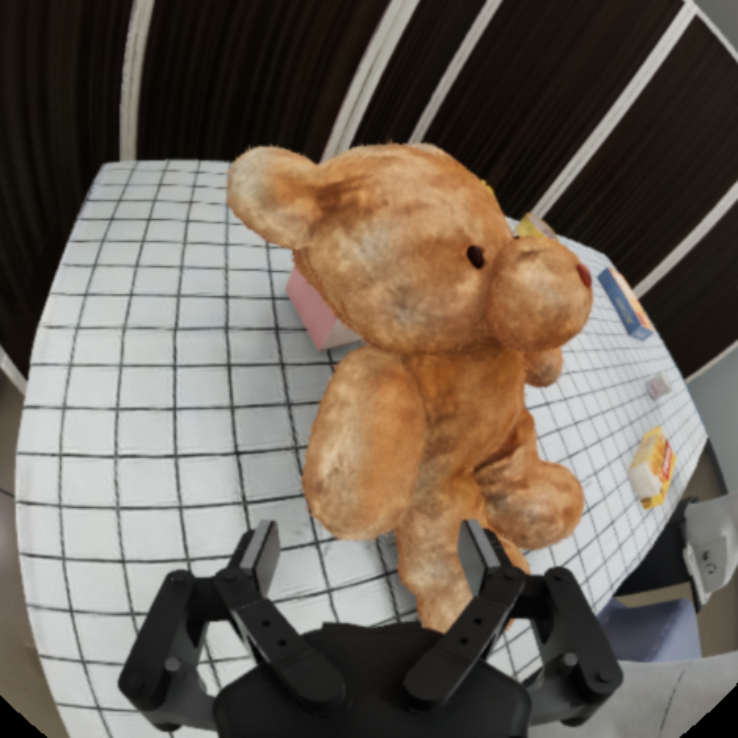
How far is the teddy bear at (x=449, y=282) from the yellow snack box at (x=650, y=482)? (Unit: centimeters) 49.9 centimeters
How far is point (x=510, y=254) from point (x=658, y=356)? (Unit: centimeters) 94.9 centimeters
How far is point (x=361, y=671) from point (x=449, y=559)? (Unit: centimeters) 15.9 centimeters
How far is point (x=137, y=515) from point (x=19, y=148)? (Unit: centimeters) 68.3 centimeters
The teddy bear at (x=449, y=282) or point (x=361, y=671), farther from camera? the teddy bear at (x=449, y=282)
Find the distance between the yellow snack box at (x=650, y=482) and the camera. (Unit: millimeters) 392 millimeters
